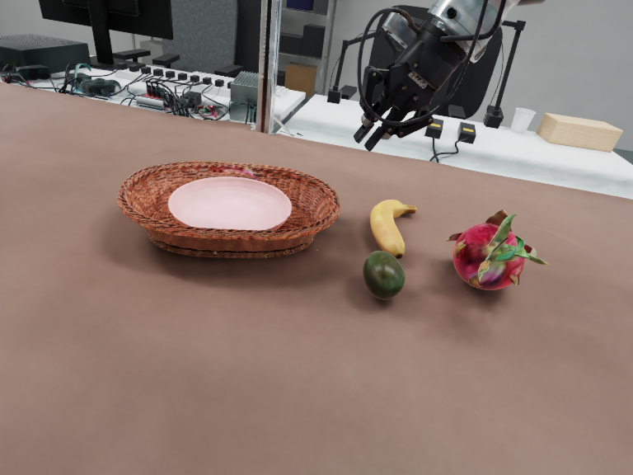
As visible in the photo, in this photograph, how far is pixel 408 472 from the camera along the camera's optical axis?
347mm

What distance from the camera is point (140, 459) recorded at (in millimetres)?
327

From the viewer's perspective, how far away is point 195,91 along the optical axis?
55.75 inches

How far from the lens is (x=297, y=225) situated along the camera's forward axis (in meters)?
0.65

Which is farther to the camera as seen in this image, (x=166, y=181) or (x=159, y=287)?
(x=166, y=181)

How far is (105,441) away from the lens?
336 mm

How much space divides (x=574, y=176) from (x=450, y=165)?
400 mm

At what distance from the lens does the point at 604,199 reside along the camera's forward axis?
1.00 m

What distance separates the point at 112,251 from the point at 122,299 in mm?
113

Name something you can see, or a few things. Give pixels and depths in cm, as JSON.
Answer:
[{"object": "green avocado", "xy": [390, 271], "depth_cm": 50.7}, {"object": "brown wicker basket", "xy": [149, 209], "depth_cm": 62.8}, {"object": "translucent cup", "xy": [521, 117], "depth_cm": 147.6}, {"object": "yellow banana", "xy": [382, 236], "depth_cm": 63.7}, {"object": "pink dragon fruit", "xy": [489, 247], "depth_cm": 51.4}]

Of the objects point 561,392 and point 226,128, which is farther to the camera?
point 226,128

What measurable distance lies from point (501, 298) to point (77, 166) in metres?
0.83

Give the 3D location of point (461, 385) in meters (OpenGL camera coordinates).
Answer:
(0.166, -0.170, -0.436)

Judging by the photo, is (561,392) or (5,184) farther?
(5,184)

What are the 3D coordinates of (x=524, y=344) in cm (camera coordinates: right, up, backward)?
(27.7, -14.2, -50.6)

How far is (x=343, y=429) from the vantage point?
14.71 inches

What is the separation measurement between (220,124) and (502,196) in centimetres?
78.5

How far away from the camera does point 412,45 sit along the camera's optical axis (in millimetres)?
519
